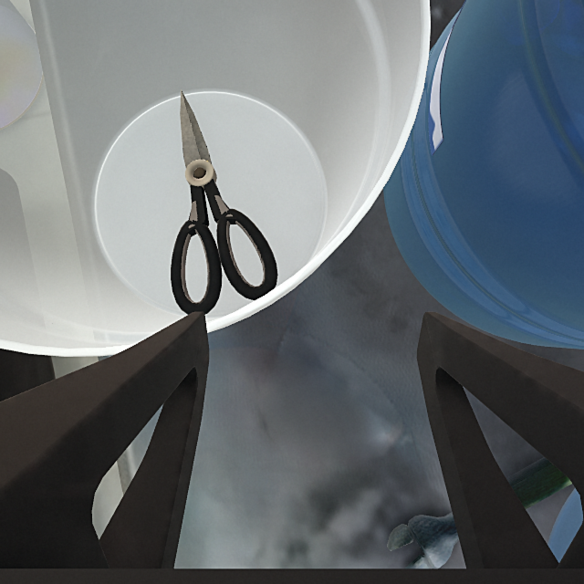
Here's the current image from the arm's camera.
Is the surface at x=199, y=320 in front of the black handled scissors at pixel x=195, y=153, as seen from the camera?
Yes.
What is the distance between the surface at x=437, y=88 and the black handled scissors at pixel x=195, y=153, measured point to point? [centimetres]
20.9
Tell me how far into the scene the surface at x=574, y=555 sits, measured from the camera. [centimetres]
5.5
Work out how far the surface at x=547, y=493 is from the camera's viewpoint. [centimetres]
36.3
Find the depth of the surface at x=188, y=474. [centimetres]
9.5
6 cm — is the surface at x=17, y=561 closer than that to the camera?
Yes.
